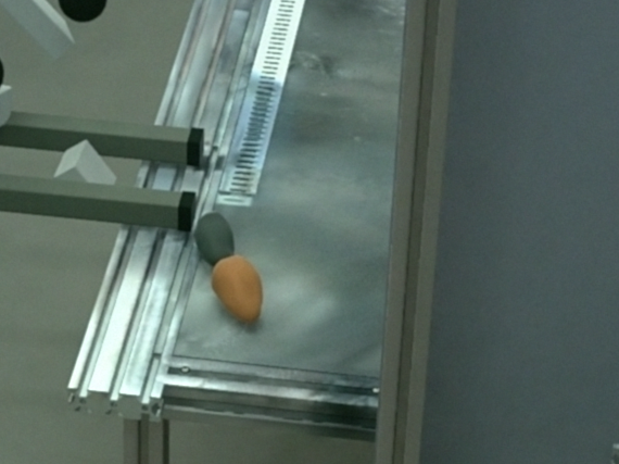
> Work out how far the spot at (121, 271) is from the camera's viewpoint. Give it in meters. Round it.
Approximately 2.5 m.
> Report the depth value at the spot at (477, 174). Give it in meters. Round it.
Approximately 2.2 m.
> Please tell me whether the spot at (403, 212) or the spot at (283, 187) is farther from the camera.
The spot at (283, 187).
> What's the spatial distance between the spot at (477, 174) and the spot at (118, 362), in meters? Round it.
Approximately 0.4 m.
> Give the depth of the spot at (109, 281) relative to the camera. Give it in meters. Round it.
Approximately 2.5 m.
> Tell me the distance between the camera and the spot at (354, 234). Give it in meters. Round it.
Approximately 2.6 m.
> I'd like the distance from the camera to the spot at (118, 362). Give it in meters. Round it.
Approximately 2.4 m.
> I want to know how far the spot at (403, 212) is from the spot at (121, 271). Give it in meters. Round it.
Approximately 0.5 m.
